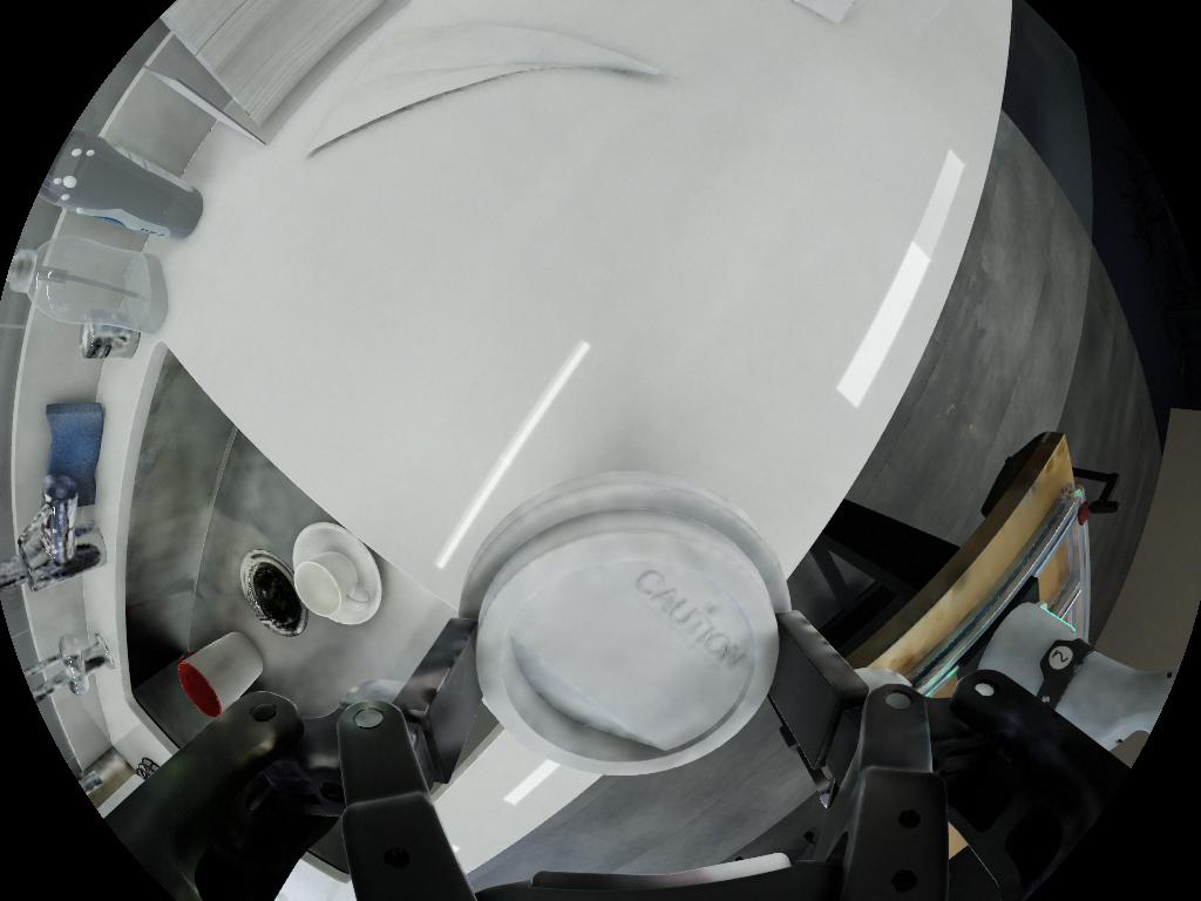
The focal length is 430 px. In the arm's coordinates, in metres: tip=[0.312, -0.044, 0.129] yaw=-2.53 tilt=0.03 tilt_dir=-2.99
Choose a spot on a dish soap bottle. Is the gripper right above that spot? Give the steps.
Dish soap bottle: pixel (175, 225)
Going straight down, the gripper lands at: (607, 520)
Gap right in the image: about -0.326 m
Gap up in the image: about 0.211 m
Image right, in the arm's axes = (cos(yaw), sin(yaw)) = (cos(-2.53), sin(-2.53)) = (-0.819, -0.574)
Image up, in the arm's axes = (-sin(yaw), cos(yaw)) = (0.574, -0.819)
Move = gap right * image right + gap up * image up = -0.326 * (-0.819, -0.574) + 0.211 * (0.574, -0.819) = (0.388, 0.014) m
New position = tip + move = (0.312, -0.044) + (0.388, 0.014) = (0.700, -0.030) m
Distance to move = sqrt(0.388^2 + 0.014^2) = 0.388 m
Lined up (within 0.02 m)? 0.388 >= 0.02, so no
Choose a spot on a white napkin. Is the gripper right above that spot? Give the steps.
White napkin: pixel (405, 61)
Going straight down, the gripper lands at: (607, 520)
Gap right in the image: about -0.142 m
Gap up in the image: about 0.313 m
Image right, in the arm's axes = (cos(yaw), sin(yaw)) = (cos(-2.53), sin(-2.53)) = (-0.819, -0.574)
Image up, in the arm's axes = (-sin(yaw), cos(yaw)) = (0.574, -0.819)
Move = gap right * image right + gap up * image up = -0.142 * (-0.819, -0.574) + 0.313 * (0.574, -0.819) = (0.296, -0.175) m
New position = tip + move = (0.312, -0.044) + (0.296, -0.175) = (0.608, -0.219) m
Distance to move = sqrt(0.296^2 + (-0.175)^2) = 0.344 m
Lined up (within 0.02 m)? 0.344 >= 0.02, so no
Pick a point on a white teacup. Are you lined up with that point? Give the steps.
White teacup: pixel (337, 581)
Going straight down, the gripper lands at: (607, 520)
Gap right in the image: about -0.259 m
Gap up in the image: about -0.104 m
Image right, in the arm's axes = (cos(yaw), sin(yaw)) = (cos(-2.53), sin(-2.53)) = (-0.819, -0.574)
Image up, in the arm's axes = (-sin(yaw), cos(yaw)) = (0.574, -0.819)
Move = gap right * image right + gap up * image up = -0.259 * (-0.819, -0.574) + (-0.104) * (0.574, -0.819) = (0.152, 0.234) m
New position = tip + move = (0.312, -0.044) + (0.152, 0.234) = (0.464, 0.190) m
Distance to move = sqrt(0.152^2 + 0.234^2) = 0.279 m
Lined up (within 0.02 m)? 0.279 >= 0.02, so no
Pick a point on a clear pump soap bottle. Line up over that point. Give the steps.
Clear pump soap bottle: pixel (138, 311)
Going straight down, the gripper lands at: (607, 520)
Gap right in the image: about -0.357 m
Gap up in the image: about 0.148 m
Image right, in the arm's axes = (cos(yaw), sin(yaw)) = (cos(-2.53), sin(-2.53)) = (-0.819, -0.574)
Image up, in the arm's axes = (-sin(yaw), cos(yaw)) = (0.574, -0.819)
Move = gap right * image right + gap up * image up = -0.357 * (-0.819, -0.574) + 0.148 * (0.574, -0.819) = (0.377, 0.084) m
New position = tip + move = (0.312, -0.044) + (0.377, 0.084) = (0.689, 0.040) m
Distance to move = sqrt(0.377^2 + 0.084^2) = 0.386 m
Lined up before moving (within 0.02 m)? 0.386 >= 0.02, so no
